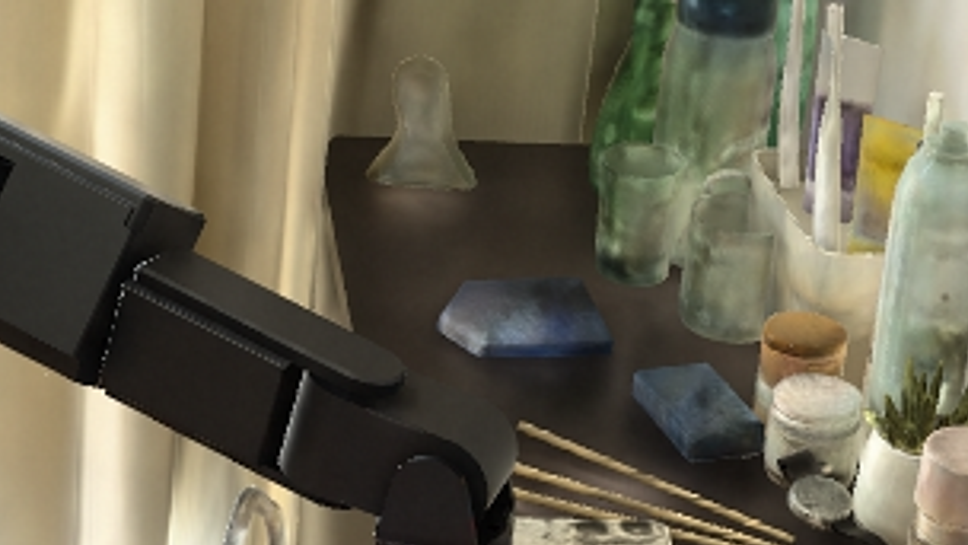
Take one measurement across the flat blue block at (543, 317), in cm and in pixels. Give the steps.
Real size ~ 10.3 cm
Edge pixels: (440, 317), (601, 317)
Size in pixels = 601 - 440 = 161 px
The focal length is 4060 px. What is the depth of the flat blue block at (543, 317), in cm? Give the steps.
Depth = focal length * real size / size in pixels = 4060 * 10.3 / 161 = 259.7 cm
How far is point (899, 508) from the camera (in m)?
2.37
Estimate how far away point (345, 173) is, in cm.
278.9
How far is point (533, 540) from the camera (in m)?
2.35
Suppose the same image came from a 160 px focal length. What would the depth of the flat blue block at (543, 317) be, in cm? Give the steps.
Depth = focal length * real size / size in pixels = 160 * 10.3 / 161 = 10.2 cm
